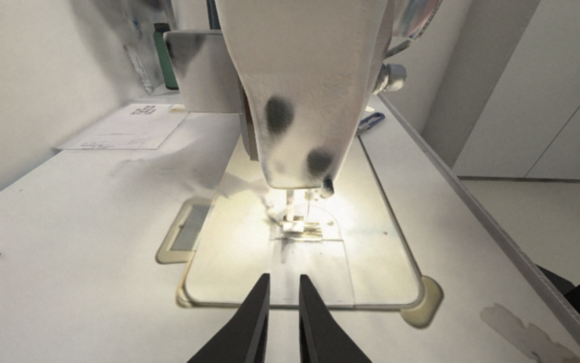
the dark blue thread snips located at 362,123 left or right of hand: Right
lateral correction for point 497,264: Right
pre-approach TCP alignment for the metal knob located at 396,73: Right 7.0 centimetres, up 8.8 centimetres
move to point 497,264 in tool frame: Right 16.4 centimetres, down 4.9 centimetres, forward 6.9 centimetres
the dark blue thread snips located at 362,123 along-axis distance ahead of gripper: 30.1 centimetres
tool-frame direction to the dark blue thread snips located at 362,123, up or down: Up
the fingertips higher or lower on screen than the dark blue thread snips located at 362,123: Lower
